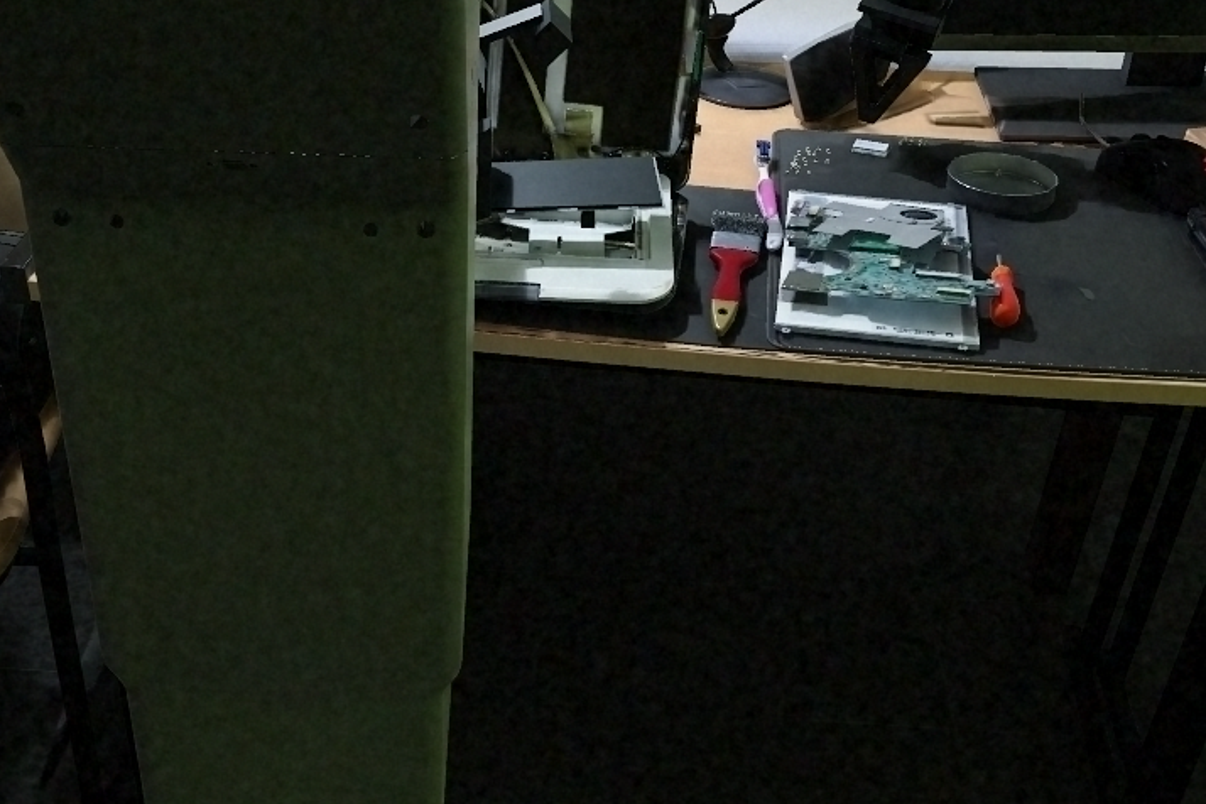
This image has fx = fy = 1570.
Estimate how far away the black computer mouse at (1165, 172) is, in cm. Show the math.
True span ~ 5.9 cm
Edges: (1150, 204), (1182, 140)
Span in the image = sqrt((1182 - 1150)**2 + (204 - 140)**2) = 72 px
Depth = focal length * true span / span in the image = 1570 * 5.9 / 72 = 128.7 cm
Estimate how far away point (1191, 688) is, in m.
1.551
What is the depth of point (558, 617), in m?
1.995
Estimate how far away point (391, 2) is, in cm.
51.0
